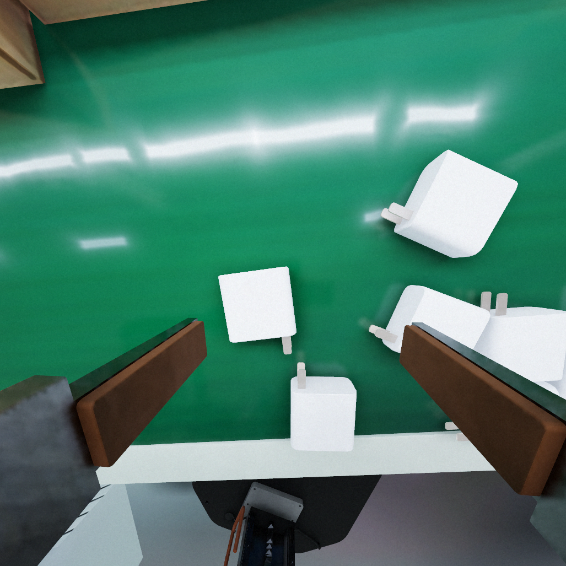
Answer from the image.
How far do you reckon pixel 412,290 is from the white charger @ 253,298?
Around 11.9 centimetres

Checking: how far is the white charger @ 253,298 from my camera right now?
Around 14.9 centimetres

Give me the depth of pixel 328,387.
Around 15.9 centimetres

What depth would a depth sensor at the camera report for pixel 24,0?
Around 16.7 centimetres

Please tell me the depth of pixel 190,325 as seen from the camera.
Around 7.4 centimetres

